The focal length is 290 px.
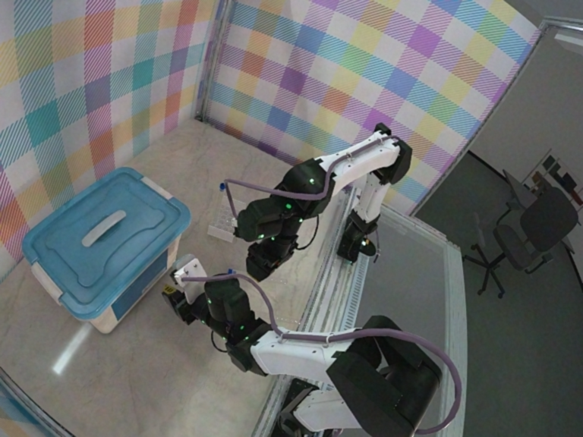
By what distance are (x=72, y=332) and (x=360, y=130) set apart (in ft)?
3.612

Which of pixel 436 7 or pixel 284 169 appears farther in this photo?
pixel 284 169

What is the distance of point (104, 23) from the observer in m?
0.464

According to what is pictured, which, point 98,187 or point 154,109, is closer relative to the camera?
point 98,187

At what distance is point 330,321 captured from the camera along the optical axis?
2.445 feet

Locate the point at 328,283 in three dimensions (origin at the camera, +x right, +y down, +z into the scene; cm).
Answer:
(10.7, 18.9, 82.7)

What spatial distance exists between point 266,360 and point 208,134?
94.7cm

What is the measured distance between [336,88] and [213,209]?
0.604 metres

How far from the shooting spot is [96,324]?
0.454 metres

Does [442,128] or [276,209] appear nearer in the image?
[276,209]

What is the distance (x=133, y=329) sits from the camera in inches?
21.80

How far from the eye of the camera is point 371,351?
29.5 centimetres

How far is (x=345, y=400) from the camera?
251 millimetres

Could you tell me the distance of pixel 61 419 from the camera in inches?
13.97

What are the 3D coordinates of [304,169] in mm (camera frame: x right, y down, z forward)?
(23, -83, 489)

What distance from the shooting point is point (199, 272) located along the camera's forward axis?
0.499m

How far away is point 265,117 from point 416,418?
112.4 centimetres
